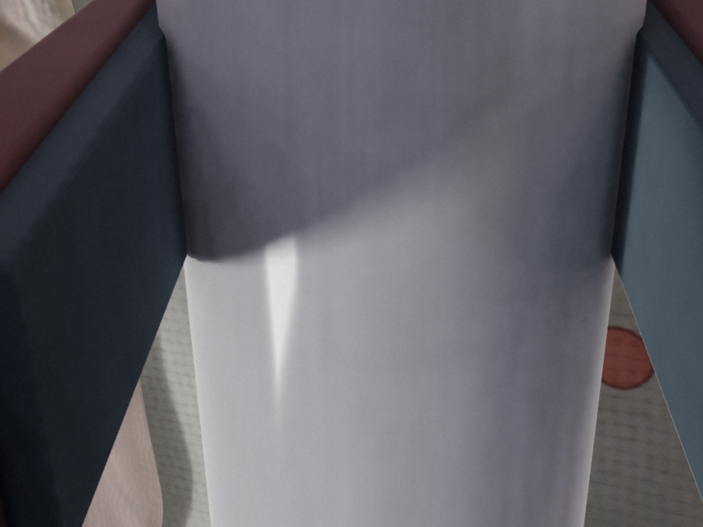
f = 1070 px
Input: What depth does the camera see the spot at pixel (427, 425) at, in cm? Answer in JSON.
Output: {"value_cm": 8.8}
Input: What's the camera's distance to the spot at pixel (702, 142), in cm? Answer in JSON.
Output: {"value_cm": 6.5}
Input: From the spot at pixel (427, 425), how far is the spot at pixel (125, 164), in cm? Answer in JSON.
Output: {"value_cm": 3.3}
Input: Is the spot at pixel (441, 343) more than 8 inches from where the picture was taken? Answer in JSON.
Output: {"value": false}
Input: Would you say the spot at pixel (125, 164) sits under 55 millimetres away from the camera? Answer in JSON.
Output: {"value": false}
